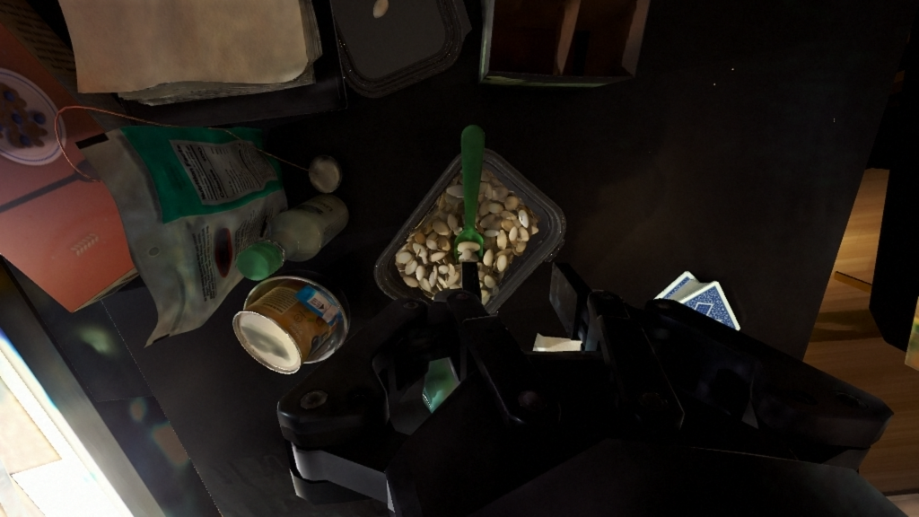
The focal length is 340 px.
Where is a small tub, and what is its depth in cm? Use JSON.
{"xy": [309, 326], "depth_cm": 35.5}
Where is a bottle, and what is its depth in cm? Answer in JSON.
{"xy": [308, 219], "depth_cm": 30.5}
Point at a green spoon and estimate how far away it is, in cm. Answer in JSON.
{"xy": [471, 153], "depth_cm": 30.7}
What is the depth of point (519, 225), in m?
0.37
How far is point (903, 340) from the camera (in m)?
0.47
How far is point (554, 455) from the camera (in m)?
0.07
